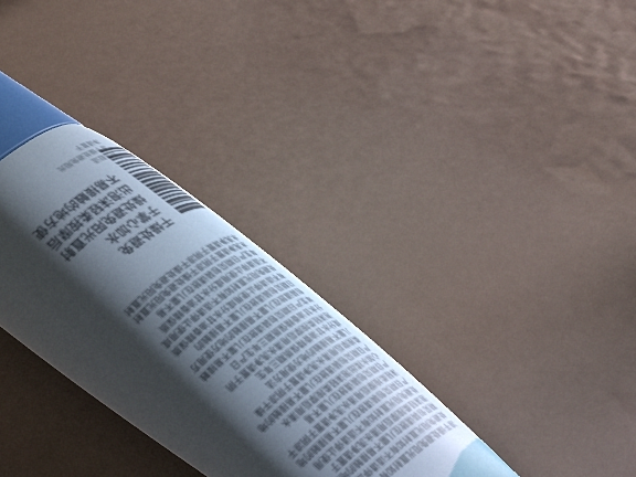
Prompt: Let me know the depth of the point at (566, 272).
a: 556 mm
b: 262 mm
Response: a: 556 mm

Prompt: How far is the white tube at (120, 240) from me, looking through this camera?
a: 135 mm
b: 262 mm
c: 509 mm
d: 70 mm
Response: c: 509 mm

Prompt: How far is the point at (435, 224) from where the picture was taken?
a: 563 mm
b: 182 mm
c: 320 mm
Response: a: 563 mm

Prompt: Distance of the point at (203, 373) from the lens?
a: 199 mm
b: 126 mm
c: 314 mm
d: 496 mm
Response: d: 496 mm

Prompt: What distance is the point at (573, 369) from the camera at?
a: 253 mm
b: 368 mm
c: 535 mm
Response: c: 535 mm

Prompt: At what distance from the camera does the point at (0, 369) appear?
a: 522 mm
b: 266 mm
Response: a: 522 mm

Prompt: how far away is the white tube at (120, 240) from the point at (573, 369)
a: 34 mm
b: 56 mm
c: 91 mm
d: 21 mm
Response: c: 91 mm

